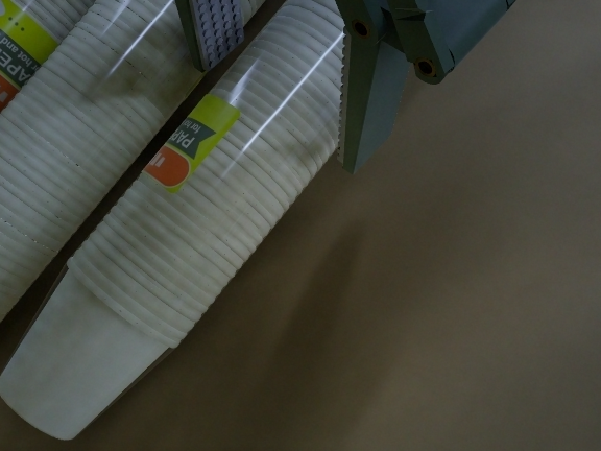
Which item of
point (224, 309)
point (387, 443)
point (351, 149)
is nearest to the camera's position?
point (351, 149)

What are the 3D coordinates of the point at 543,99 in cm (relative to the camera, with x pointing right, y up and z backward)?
(9.8, 5.1, -28.7)

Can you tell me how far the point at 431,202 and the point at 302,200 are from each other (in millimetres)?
53

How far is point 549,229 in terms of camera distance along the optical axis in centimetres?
27.3

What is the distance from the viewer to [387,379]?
0.267m

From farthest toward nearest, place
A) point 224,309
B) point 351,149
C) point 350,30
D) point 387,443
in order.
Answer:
point 224,309, point 387,443, point 351,149, point 350,30

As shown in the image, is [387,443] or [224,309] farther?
[224,309]

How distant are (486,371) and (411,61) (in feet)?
0.441

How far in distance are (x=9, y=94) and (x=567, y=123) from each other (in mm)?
225

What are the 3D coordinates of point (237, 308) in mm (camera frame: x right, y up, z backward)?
(-25, -33, -284)

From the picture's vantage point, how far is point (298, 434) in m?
0.267

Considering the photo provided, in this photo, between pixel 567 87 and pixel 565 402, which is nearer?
pixel 565 402

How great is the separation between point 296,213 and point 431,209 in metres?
0.054

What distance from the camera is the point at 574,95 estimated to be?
28.6 cm

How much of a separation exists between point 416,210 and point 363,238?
0.024 metres

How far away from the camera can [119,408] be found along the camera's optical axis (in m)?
0.281

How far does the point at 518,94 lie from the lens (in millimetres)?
290

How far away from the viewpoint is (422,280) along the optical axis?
27.5cm

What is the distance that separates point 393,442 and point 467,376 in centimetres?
3.7

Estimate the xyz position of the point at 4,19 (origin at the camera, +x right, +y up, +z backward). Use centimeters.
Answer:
(-11.7, 8.2, -28.0)

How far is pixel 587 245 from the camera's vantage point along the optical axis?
0.881 feet

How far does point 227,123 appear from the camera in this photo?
24.9cm
